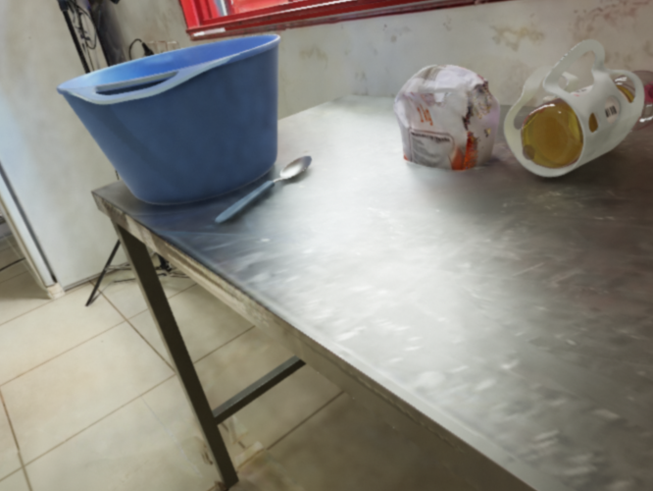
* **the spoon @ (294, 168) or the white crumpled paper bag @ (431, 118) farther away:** The spoon.
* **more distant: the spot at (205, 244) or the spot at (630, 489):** The spot at (205, 244).
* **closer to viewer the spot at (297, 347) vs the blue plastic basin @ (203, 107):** The spot at (297, 347).
